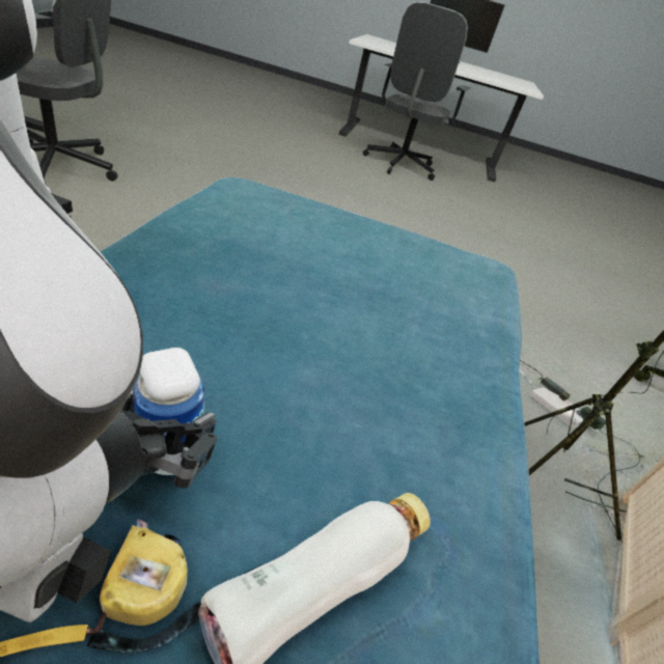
How far is the yellow tape measure near (158, 568) from the spot at (321, 232), in meters?
Answer:
0.724
Let me know the depth of the light stand near (647, 352). Use meters.
Answer:
1.116
Can you measure the white bottle near (252, 620) to the power strip near (561, 402), in meters?
Answer:
1.818
closer one? the power strip near (561, 402) / the white bottle near (252, 620)
Answer:
white bottle
